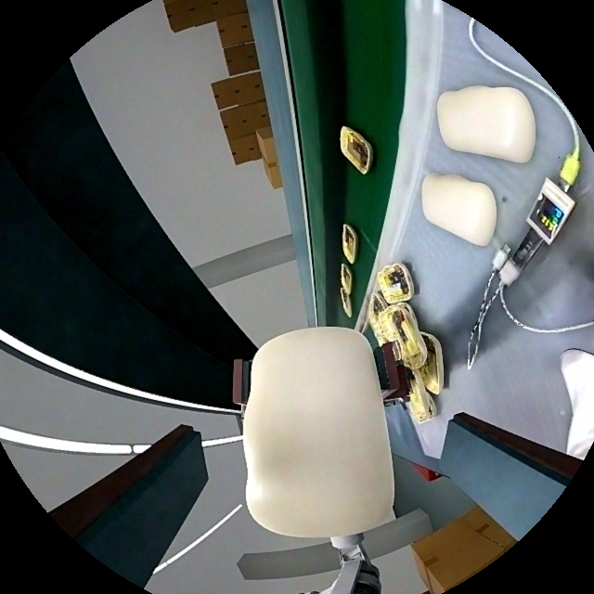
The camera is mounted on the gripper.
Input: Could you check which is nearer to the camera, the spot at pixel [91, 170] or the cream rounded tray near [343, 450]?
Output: cream rounded tray near [343, 450]
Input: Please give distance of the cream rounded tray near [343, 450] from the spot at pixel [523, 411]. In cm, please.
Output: 23.3
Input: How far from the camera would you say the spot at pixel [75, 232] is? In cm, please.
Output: 53.3
